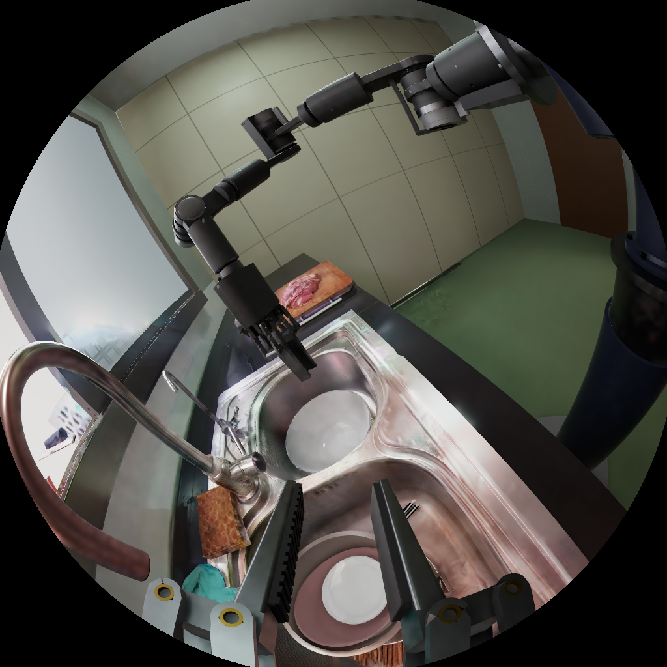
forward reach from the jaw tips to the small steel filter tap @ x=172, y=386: 6.1 inches
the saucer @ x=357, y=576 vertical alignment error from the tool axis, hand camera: 10.7 inches down
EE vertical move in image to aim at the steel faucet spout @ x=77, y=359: Up
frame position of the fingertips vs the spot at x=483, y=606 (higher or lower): Higher
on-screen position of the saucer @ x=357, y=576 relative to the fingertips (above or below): Below
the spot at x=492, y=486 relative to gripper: 6.4 inches to the right, 3.3 inches down, 2.9 inches forward
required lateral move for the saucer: Right
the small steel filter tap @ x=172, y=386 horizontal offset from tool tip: 8.1 inches to the left
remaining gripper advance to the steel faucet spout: 1.6 inches
